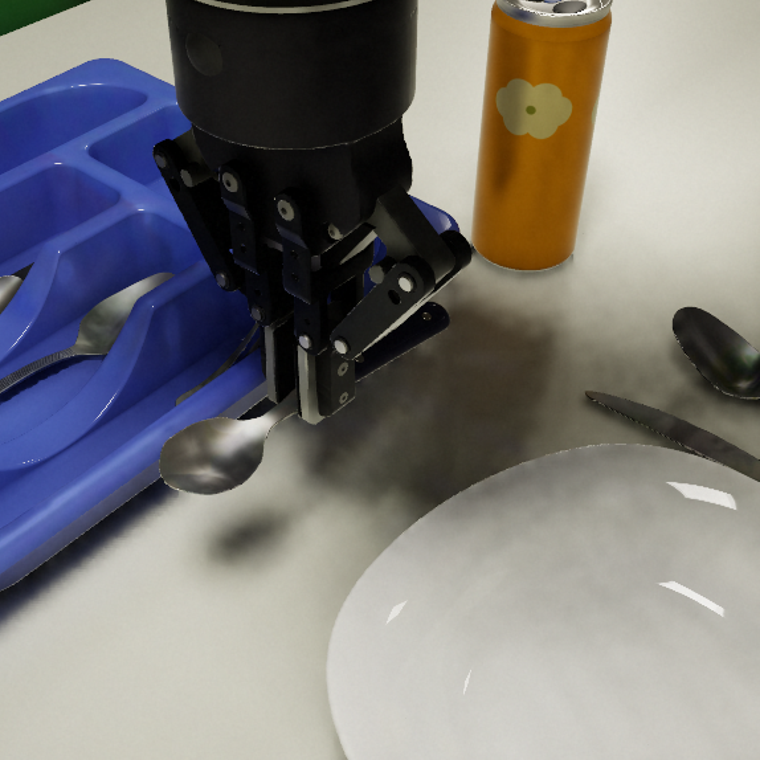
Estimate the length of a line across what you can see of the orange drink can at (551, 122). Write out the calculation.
Real span ≈ 5.7 cm
Opposite edges: (482, 111), (594, 129)
Apparent span = √((594 - 482)² + (129 - 111)²) = 113 px
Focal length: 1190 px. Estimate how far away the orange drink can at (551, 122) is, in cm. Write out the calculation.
Depth = focal length · real span / apparent span = 1190 · 5.7 / 113 = 60.0 cm
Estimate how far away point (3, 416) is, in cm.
54.9
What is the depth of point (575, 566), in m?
0.466
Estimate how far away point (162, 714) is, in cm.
43.1
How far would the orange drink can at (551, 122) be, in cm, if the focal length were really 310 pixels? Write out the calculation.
Depth = focal length · real span / apparent span = 310 · 5.7 / 113 = 15.6 cm
